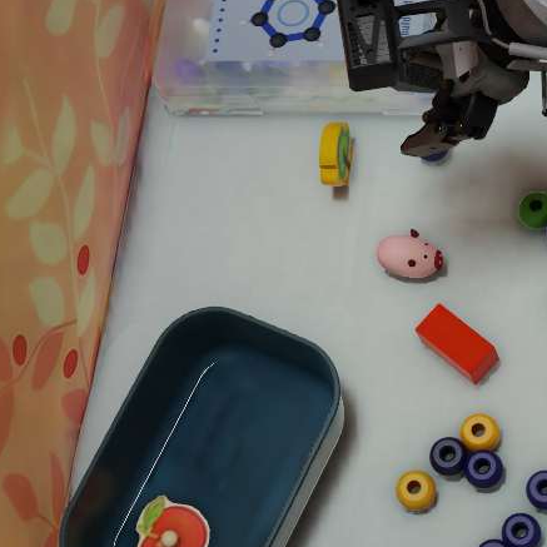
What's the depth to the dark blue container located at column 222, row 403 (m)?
1.32m
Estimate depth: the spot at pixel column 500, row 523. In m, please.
1.22m
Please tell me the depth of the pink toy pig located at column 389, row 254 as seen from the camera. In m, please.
1.30m
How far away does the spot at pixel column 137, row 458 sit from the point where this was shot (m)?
1.30m
